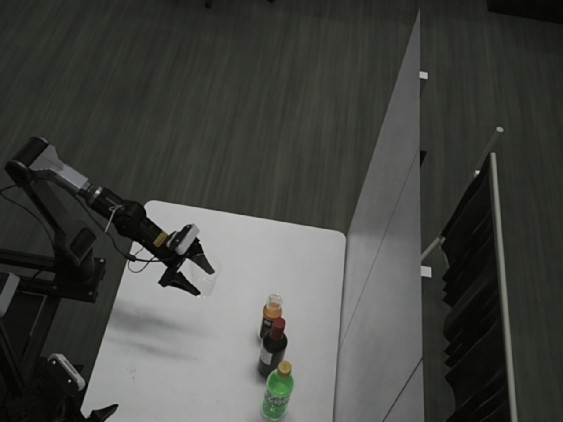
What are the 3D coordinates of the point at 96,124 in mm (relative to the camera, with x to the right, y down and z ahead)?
(-859, -401, 3239)

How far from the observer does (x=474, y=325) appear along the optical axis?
6.772 ft

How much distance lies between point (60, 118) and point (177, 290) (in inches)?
66.07

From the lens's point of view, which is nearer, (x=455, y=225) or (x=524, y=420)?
(x=455, y=225)

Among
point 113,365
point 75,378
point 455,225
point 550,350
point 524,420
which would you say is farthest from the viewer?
point 550,350

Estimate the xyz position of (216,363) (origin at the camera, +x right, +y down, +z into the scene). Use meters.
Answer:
(-0.165, 0.386, 1.762)

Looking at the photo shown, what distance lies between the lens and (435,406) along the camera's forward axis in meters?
2.570

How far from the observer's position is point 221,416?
167.9 centimetres

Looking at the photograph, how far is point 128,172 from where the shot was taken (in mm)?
3086

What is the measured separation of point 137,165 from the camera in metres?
3.116

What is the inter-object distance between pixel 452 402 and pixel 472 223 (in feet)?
2.466

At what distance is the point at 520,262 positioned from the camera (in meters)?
3.035

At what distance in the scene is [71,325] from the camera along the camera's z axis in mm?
2599

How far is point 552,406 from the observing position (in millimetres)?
2627

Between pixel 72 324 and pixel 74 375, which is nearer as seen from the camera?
pixel 74 375

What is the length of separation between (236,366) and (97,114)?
1895 mm

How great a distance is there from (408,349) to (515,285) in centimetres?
208.9
